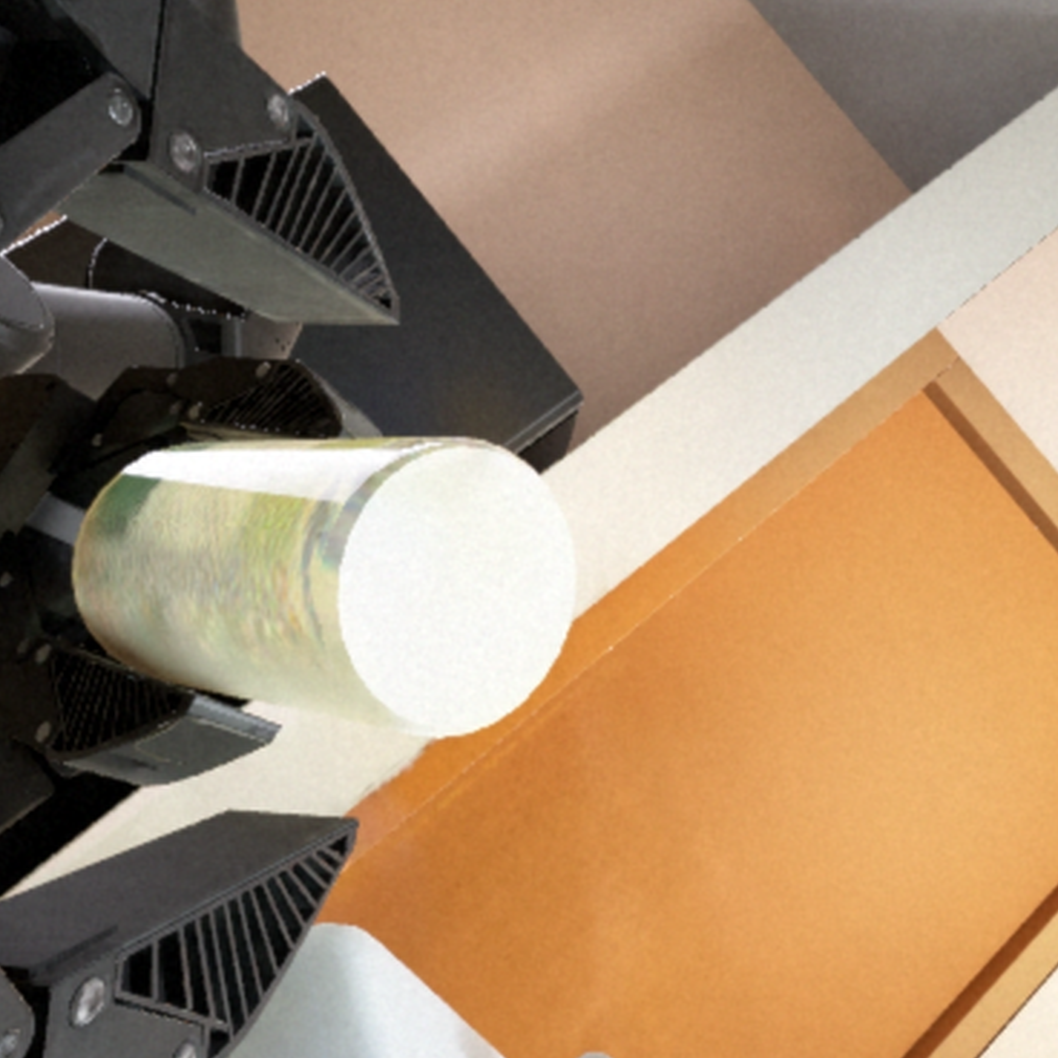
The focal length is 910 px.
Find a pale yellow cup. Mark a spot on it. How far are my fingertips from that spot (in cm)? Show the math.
Where the fingertips would meet: pixel (364, 590), depth ≈ 19.4 cm
Pale yellow cup: pixel (444, 539), depth ≈ 16.5 cm
Ahead = object depth - fingertip depth = 16.5 - 19.4 = -2.9 cm
Right of the fingertips ≈ 2.4 cm
Down from the fingertips ≈ -1.3 cm
Distance = sqrt(ahead^2 + right^2 + down^2) = sqrt((-2.9)^2 + 2.4^2 + (-1.3)^2) = 4.0 cm
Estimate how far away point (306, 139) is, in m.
0.14
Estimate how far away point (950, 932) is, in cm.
104.5
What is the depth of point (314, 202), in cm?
14.9
